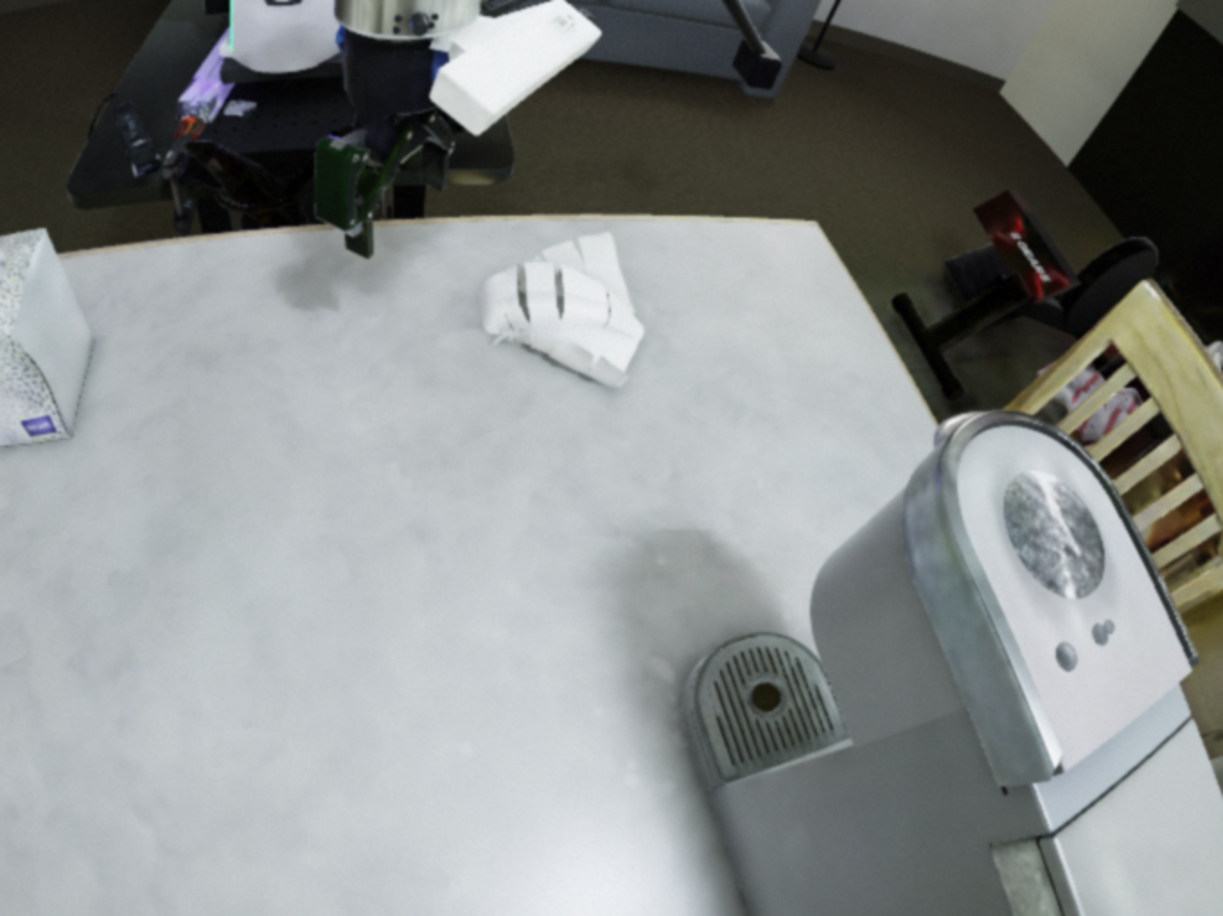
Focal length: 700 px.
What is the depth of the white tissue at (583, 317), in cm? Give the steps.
Real span ≈ 11.9 cm
Edges: (512, 342), (632, 301)
Span in pixels = sqrt((632 - 512)^2 + (342 - 301)^2) = 127 px
Depth = focal length * real span / span in pixels = 700 * 11.9 / 127 = 65.6 cm
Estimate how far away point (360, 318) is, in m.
0.570
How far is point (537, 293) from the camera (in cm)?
58.5
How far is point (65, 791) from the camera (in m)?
0.282
